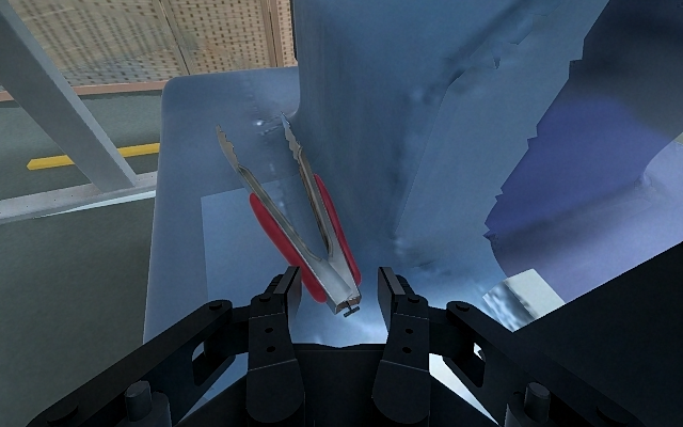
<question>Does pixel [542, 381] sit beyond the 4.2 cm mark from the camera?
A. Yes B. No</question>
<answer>A.</answer>
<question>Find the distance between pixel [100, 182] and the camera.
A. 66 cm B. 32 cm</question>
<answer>A.</answer>
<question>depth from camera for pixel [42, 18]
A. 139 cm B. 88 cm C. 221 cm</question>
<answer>B.</answer>
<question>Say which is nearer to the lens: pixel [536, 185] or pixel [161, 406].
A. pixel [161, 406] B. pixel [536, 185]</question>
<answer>A.</answer>
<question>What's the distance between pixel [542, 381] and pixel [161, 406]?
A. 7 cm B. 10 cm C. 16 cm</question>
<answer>B.</answer>
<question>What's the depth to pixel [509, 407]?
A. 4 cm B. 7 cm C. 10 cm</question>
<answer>B.</answer>
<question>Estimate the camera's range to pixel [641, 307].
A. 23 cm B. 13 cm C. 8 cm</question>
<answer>C.</answer>
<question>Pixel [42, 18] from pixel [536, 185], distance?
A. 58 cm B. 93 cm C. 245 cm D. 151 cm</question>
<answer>D.</answer>
